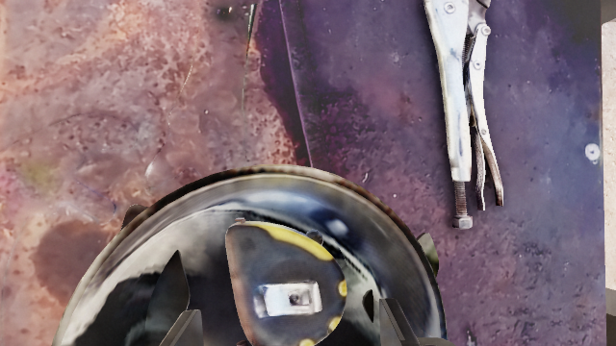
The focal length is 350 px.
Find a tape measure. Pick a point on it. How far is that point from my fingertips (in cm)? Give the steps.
Where the fingertips would meet: at (292, 315), depth ≈ 15.9 cm
Tape measure: at (292, 263), depth ≈ 20.9 cm
Ahead = object depth - fingertip depth = 20.9 - 15.9 = 5.0 cm
Right of the fingertips ≈ -0.2 cm
Down from the fingertips ≈ -1.0 cm
Distance = √(ahead² + right² + down²) = √(5.0² + (-0.2)² + (-1.0)²) = 5.1 cm
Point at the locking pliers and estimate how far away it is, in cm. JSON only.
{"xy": [465, 42], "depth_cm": 29.5}
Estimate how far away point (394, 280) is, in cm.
21.5
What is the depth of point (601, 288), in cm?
32.2
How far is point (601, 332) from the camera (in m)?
0.32
